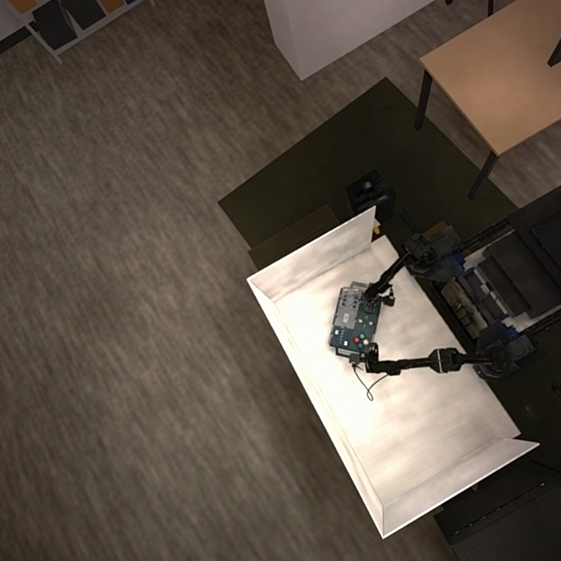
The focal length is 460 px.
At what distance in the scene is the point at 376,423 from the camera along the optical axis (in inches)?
90.21

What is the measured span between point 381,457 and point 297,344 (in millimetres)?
695

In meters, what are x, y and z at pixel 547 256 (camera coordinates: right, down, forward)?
(1.298, -0.115, 2.210)

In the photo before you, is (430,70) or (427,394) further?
(430,70)

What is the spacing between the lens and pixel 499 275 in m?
2.327

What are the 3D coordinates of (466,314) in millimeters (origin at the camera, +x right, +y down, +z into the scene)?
(1048, 190, 2565)

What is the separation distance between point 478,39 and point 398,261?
1.661 m

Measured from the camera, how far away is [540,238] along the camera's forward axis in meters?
2.221

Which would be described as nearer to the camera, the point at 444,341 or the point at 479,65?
the point at 444,341

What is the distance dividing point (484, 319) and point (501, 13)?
1.860 metres

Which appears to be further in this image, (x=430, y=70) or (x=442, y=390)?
(x=430, y=70)

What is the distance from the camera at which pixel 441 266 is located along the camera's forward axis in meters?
2.298

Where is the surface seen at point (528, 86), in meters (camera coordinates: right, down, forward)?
(1.402, -1.096, 2.571)

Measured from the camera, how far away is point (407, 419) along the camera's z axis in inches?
89.41

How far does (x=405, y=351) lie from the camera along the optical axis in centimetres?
234.9

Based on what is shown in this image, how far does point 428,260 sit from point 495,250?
1.444 ft

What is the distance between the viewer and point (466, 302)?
249.8 centimetres

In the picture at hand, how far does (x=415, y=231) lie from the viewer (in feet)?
10.528

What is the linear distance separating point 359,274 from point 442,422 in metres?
0.852

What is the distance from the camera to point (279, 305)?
8.279 feet

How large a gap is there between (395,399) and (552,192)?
4.270 ft

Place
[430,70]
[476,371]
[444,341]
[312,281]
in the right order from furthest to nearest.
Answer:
[430,70] → [312,281] → [444,341] → [476,371]

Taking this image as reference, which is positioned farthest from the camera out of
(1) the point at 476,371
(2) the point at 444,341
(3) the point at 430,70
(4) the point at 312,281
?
(3) the point at 430,70
